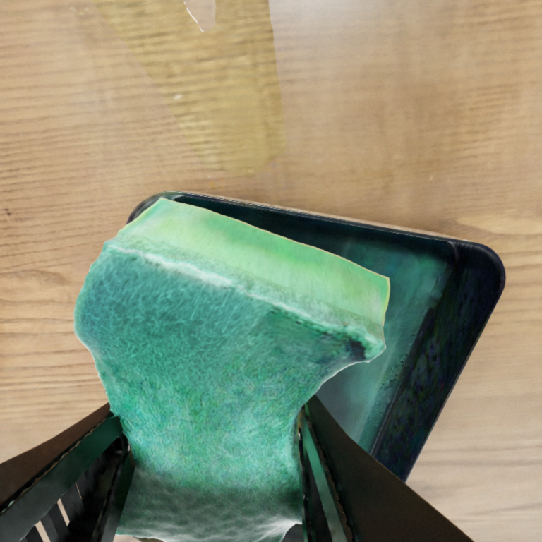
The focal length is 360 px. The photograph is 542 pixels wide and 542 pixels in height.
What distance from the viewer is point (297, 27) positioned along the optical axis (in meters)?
0.170

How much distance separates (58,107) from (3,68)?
2.8cm

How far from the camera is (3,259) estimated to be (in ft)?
0.717

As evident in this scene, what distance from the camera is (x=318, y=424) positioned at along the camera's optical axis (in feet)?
0.302

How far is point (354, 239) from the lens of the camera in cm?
20.6

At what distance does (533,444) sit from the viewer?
0.952 feet

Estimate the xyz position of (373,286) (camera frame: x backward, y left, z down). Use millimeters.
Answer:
(-94, -27, 4)

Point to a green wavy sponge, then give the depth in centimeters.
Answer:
[274,322], 7.8 centimeters

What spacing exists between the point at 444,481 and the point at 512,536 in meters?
0.115

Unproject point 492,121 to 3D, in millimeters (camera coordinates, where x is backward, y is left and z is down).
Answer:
(-188, -115, -78)

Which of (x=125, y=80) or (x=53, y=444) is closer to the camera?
(x=53, y=444)

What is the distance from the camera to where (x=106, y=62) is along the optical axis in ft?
0.575

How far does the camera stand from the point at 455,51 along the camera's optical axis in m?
0.174

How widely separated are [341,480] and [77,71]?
20.6 centimetres

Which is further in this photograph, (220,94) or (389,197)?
(389,197)

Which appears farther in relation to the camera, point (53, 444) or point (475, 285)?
point (475, 285)

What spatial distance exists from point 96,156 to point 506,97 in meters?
0.216

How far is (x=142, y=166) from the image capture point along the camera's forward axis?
0.196m
